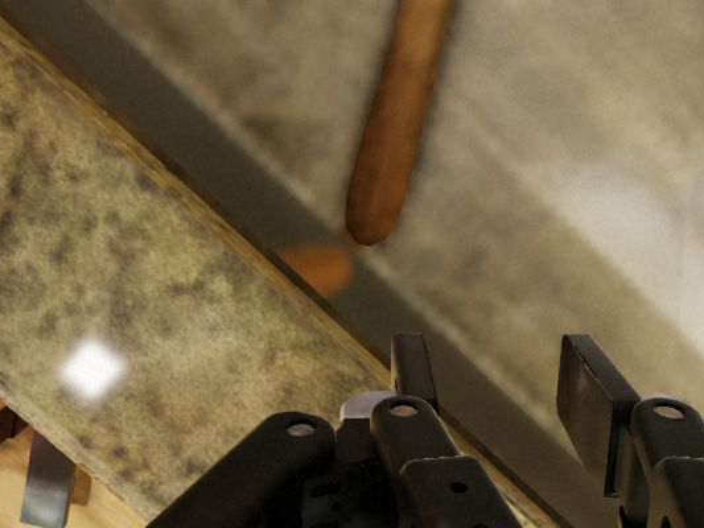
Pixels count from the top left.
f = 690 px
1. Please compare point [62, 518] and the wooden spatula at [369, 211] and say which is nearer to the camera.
The wooden spatula at [369, 211]
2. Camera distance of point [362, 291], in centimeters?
29.2 cm
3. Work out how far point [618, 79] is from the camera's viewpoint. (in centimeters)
34.9 cm
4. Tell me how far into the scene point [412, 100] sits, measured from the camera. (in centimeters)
34.2 cm
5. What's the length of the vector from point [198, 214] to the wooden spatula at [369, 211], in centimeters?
15.6 cm
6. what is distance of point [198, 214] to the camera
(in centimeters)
20.8 cm
